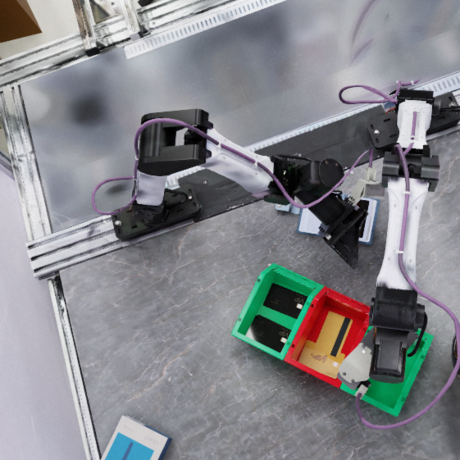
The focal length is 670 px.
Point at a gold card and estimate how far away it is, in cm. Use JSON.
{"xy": [337, 327], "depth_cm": 139.3}
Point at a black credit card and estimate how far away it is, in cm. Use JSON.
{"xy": [290, 307], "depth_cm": 142.1}
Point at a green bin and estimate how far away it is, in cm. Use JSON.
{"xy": [309, 291], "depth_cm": 140.9}
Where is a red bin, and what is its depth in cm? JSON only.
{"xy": [342, 307], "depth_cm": 139.2}
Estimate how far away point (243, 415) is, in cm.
138.1
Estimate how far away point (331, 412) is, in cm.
135.5
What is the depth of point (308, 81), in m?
1.552
